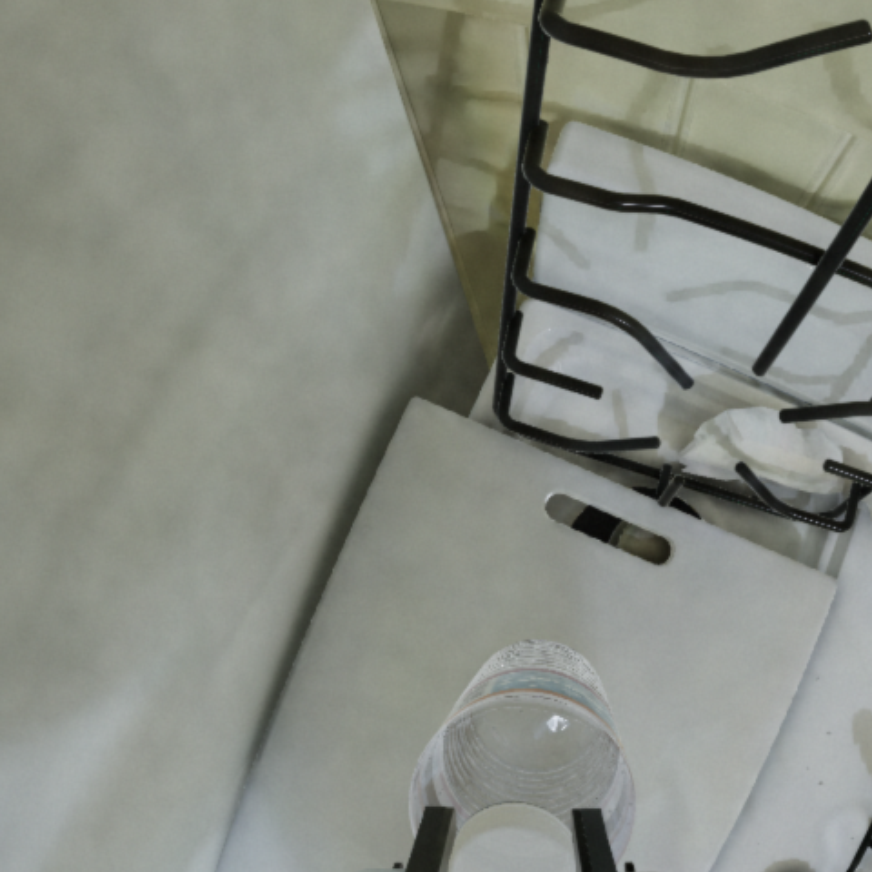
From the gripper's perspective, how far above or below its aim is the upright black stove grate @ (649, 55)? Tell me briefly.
Target offset 7.8 inches up.
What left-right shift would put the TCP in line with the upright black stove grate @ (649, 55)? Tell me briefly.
1.4 inches right.
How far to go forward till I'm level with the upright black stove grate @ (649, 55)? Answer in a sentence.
I'd say 0.6 inches.
